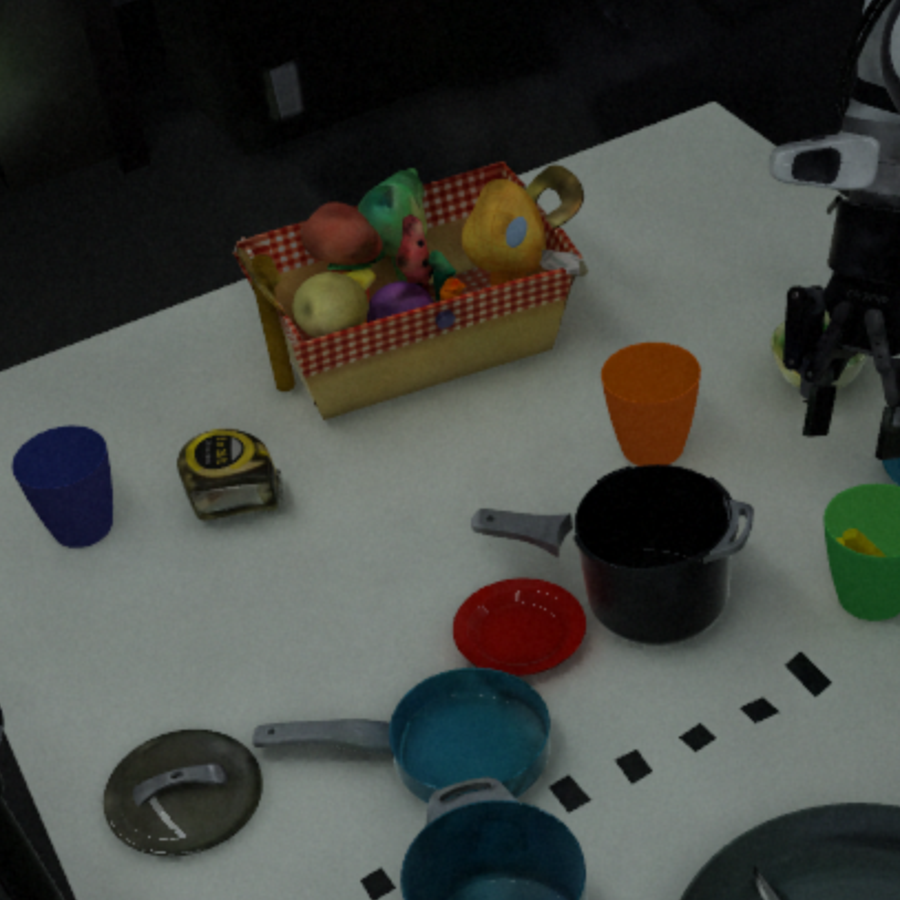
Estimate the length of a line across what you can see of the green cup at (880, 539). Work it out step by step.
Real span ≈ 9.9 cm
Opposite edges: (880, 484), (880, 621)
Apparent span = 621 - 484 = 137 px
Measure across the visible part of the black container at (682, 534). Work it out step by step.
Real span ≈ 13.5 cm
Opposite edges: (624, 638), (681, 466)
Apparent span = √((681 - 624)² + (638 - 466)²) = 181 px
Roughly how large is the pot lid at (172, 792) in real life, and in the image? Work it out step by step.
Real span ≈ 11.5 cm
Opposite edges: (103, 792), (262, 792)
Apparent span = 262 - 103 = 159 px
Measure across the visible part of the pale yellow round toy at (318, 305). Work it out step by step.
Real span ≈ 6.1 cm
Opposite edges: (294, 313), (364, 291)
Apparent span = √((364 - 294)² + (313 - 291)²) = 73 px
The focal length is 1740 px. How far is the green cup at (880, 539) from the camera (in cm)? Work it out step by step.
Depth = focal length · real span / apparent span = 1740 · 9.9 / 137 = 125.7 cm
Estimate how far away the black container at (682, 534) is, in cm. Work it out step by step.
Depth = focal length · real span / apparent span = 1740 · 13.5 / 181 = 129.8 cm
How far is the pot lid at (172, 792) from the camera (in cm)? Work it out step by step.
Depth = focal length · real span / apparent span = 1740 · 11.5 / 159 = 125.8 cm
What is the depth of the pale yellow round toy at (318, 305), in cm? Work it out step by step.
Depth = focal length · real span / apparent span = 1740 · 6.1 / 73 = 145.4 cm
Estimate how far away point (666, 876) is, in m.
1.133
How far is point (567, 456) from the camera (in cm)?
143.8
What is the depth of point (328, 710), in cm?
127.4
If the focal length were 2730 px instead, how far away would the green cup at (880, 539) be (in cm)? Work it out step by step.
Depth = focal length · real span / apparent span = 2730 · 9.9 / 137 = 197.3 cm
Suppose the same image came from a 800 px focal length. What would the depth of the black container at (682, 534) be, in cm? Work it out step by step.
Depth = focal length · real span / apparent span = 800 · 13.5 / 181 = 59.7 cm
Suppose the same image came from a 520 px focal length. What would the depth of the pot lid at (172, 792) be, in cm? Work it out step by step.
Depth = focal length · real span / apparent span = 520 · 11.5 / 159 = 37.6 cm
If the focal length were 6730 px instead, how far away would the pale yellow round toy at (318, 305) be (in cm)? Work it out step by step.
Depth = focal length · real span / apparent span = 6730 · 6.1 / 73 = 562.4 cm
